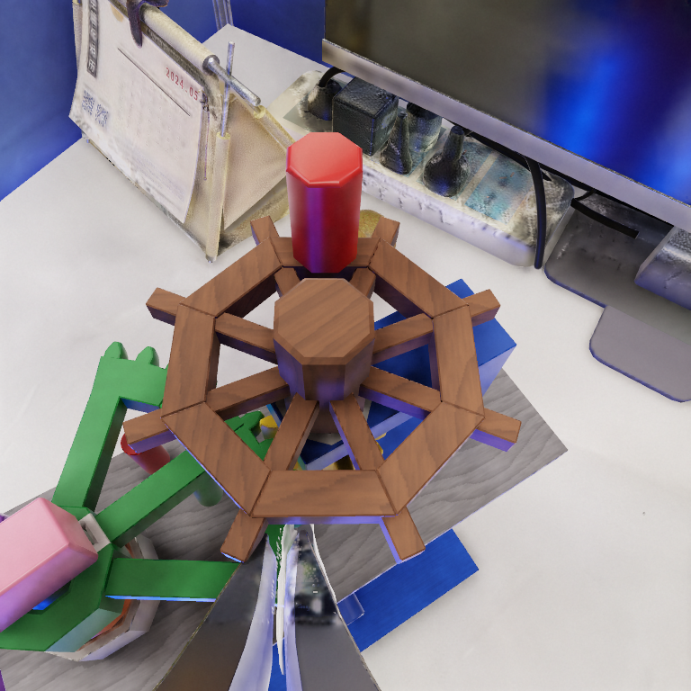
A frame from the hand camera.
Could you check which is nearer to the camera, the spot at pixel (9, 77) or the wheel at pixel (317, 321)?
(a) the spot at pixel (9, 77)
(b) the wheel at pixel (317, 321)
(b) the wheel at pixel (317, 321)

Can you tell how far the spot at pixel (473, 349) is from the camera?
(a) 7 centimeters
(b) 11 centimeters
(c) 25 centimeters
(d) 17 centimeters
(b) 11 centimeters

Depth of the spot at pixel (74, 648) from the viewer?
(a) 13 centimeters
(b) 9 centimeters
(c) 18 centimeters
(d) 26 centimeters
(a) 13 centimeters

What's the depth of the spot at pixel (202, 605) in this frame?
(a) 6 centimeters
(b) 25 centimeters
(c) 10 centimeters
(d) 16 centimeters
(d) 16 centimeters

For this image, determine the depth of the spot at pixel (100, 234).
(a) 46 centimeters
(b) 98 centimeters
(a) 46 centimeters

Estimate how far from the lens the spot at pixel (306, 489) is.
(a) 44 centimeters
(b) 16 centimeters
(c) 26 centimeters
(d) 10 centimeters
(d) 10 centimeters

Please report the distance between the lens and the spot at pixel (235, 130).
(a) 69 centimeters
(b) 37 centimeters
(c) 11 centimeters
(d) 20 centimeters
(b) 37 centimeters

